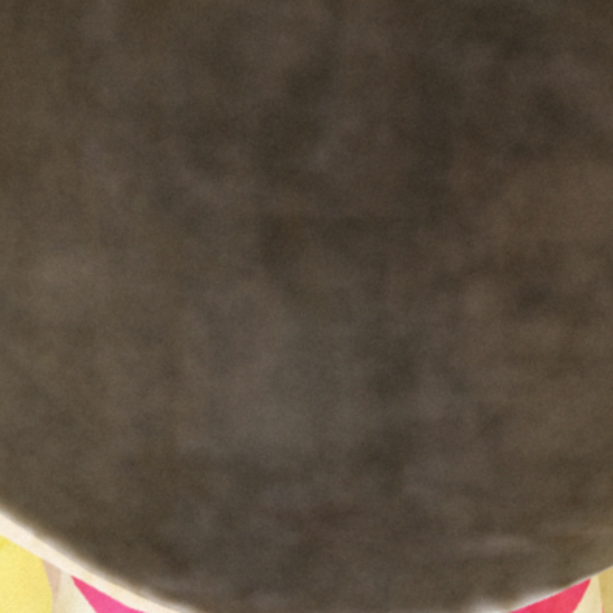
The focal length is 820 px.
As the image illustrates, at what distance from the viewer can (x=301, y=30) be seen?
46 millimetres

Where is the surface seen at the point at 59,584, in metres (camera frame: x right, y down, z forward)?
(-0.029, 0.033, 0.098)

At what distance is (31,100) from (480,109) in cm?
2.7

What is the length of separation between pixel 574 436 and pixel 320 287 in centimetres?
2.2

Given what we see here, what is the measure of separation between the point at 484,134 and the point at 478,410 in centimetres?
1.7

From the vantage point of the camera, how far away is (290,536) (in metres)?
0.056

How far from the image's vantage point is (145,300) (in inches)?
1.94

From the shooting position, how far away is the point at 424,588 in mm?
61

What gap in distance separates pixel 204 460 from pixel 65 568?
1.10 inches

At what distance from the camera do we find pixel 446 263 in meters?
0.047

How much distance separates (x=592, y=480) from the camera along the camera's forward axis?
0.058m

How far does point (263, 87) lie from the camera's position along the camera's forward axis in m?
0.046

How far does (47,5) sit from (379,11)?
20mm

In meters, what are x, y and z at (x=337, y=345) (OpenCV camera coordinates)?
(0.002, 0.002, 0.048)

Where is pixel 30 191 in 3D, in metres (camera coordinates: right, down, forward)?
(-0.017, -0.007, 0.051)

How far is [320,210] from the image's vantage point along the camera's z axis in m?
0.046

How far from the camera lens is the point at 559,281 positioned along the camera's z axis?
0.049m

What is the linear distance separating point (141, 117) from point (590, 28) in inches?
1.06
